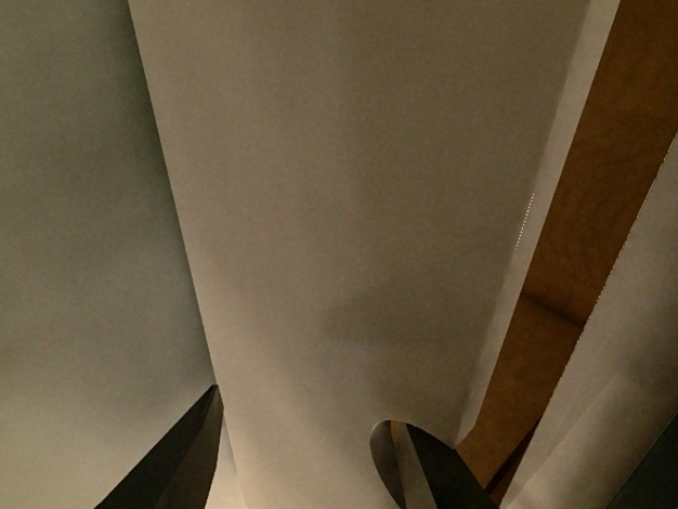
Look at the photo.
Taking the spot at pixel x=294, y=79 as the reference, the spot at pixel x=587, y=379 is farther away by 5.7 centimetres.
The spot at pixel x=281, y=261 lies at roughly 10.9 centimetres from the camera.
The z-distance from the camera to the spot at pixel x=598, y=272 is 31.7 centimetres.
